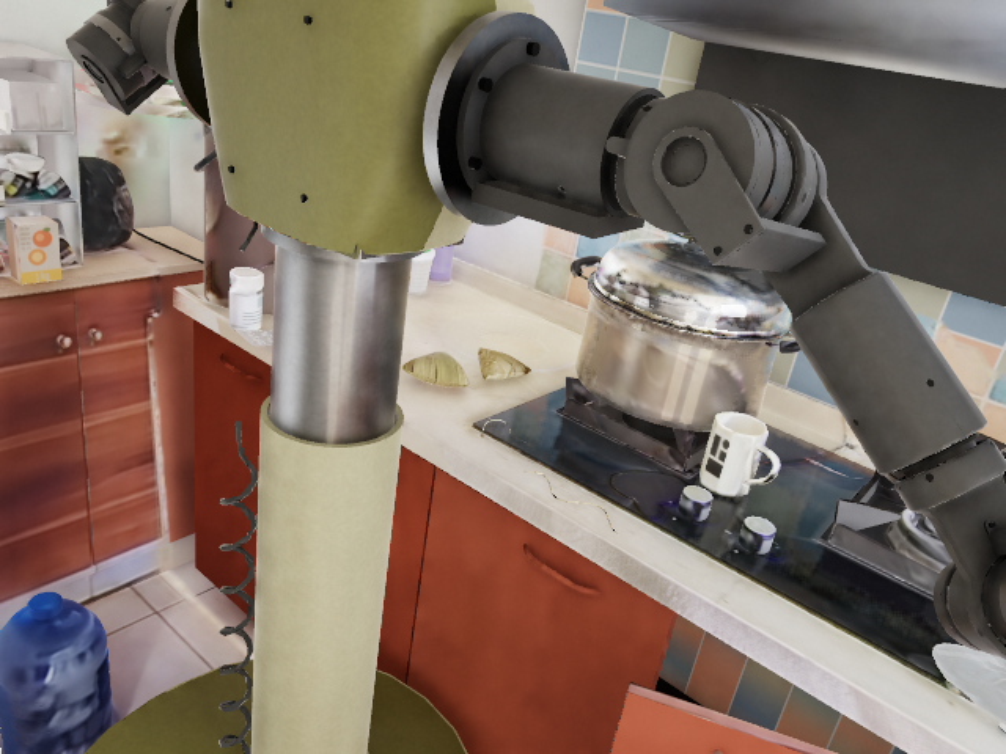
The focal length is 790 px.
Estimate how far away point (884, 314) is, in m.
0.513
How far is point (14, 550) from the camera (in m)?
1.636
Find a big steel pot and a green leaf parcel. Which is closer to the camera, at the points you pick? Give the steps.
Big steel pot: at (609, 357), depth ≈ 117.1 cm
Green leaf parcel: at (502, 365), depth ≈ 137.5 cm
Compare the depths: 117.1 < 137.5
Answer: big steel pot
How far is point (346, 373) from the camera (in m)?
0.796
